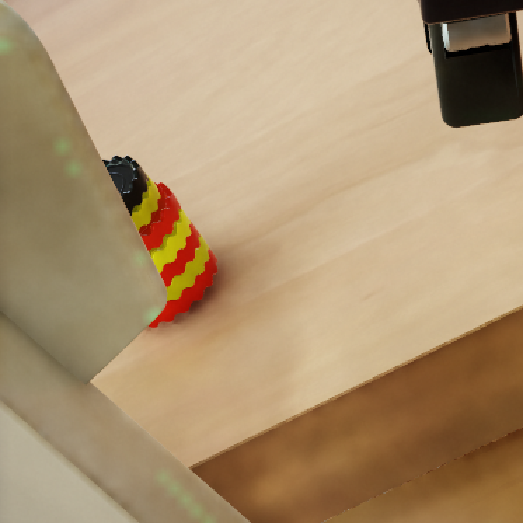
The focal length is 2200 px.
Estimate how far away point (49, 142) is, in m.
0.445
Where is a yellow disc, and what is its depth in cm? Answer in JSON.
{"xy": [177, 282], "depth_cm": 63.0}
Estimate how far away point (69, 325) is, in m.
0.469
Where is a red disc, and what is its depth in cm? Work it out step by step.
Pixel: (198, 289)
Endpoints: (166, 322), (217, 258)
Size in pixels = √((217 − 166)² + (322 − 258)²) = 82 px
True size ≈ 2.5 cm
Depth = focal length × true size ÷ size in pixels = 2200 × 2.5 ÷ 82 = 67.1 cm
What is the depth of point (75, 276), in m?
0.464
